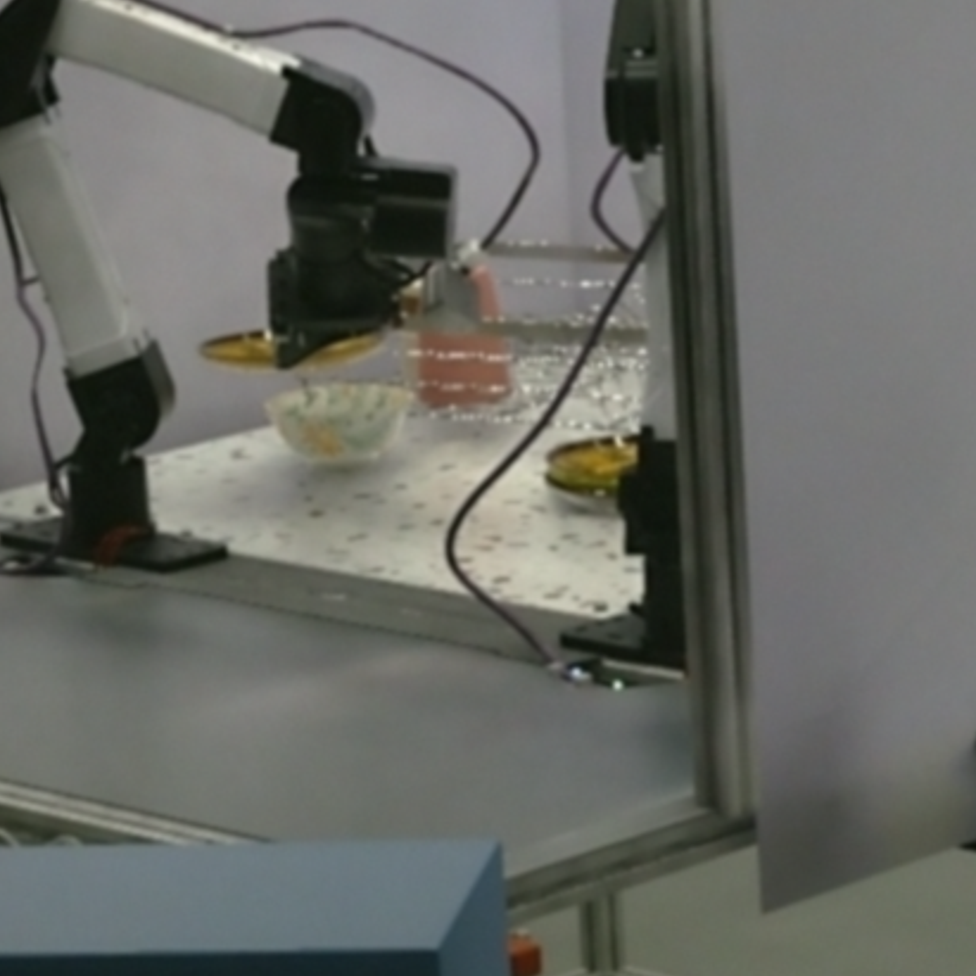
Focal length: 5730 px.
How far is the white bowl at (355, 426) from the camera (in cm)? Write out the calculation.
Actual span ≈ 9.8 cm
Edges: (276, 428), (398, 428)
Span in the image = 398 − 276 = 122 px
Distance = focal length × actual span / span in the image = 5730 × 9.8 / 122 = 460.3 cm
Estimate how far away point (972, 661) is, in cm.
367.2
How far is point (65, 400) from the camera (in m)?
4.683
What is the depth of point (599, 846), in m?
3.455
